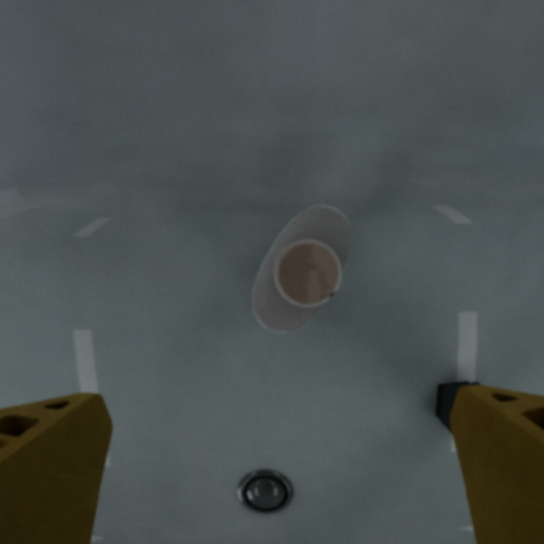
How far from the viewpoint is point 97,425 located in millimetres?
89

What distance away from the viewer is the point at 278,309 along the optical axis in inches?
7.75

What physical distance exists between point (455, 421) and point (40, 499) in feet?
0.34

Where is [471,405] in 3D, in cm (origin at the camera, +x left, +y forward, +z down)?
(-4.9, 8.2, 3.2)

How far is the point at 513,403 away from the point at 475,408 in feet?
0.03

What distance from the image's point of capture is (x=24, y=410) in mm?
75

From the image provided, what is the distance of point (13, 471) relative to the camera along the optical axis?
0.178ft

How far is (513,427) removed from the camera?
0.06 metres

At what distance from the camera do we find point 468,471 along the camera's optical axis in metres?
0.08

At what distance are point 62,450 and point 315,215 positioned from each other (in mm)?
157

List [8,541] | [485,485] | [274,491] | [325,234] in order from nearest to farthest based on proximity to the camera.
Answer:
[8,541], [485,485], [325,234], [274,491]

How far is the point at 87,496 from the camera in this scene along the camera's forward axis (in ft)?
0.26

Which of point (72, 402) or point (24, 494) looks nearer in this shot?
point (24, 494)

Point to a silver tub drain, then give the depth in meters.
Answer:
(256,496), 0.386 meters

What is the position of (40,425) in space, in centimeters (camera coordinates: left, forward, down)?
(5.1, 6.8, 3.3)

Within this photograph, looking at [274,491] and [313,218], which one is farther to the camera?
[274,491]

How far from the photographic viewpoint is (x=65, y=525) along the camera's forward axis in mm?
66

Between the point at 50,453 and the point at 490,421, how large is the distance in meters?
0.10
